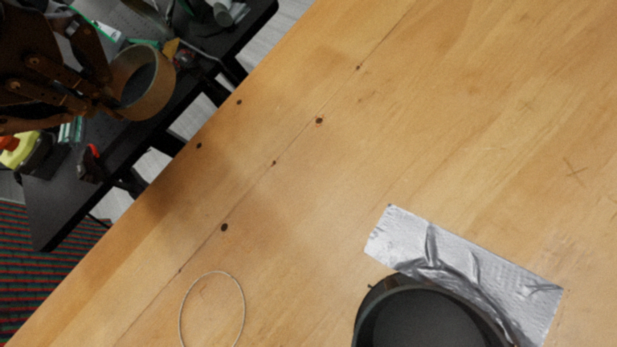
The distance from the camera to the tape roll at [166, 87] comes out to 29.3 cm.
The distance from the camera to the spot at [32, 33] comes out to 20.4 cm.
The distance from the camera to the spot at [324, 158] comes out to 28.7 cm.
